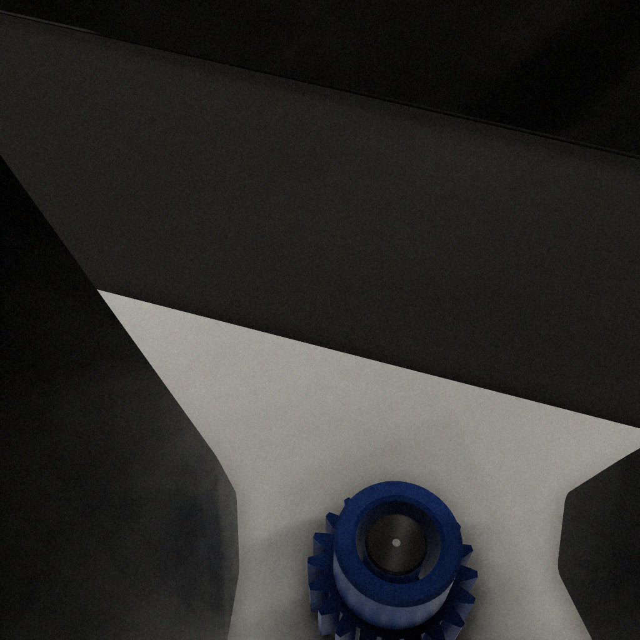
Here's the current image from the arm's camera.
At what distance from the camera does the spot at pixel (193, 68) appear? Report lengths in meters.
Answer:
about 0.192 m
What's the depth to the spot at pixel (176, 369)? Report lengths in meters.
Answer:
about 0.125 m
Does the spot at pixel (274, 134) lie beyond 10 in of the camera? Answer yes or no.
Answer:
no
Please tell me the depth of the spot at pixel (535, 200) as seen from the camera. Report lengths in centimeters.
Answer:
about 16.0 cm
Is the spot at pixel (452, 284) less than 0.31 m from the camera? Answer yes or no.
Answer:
yes
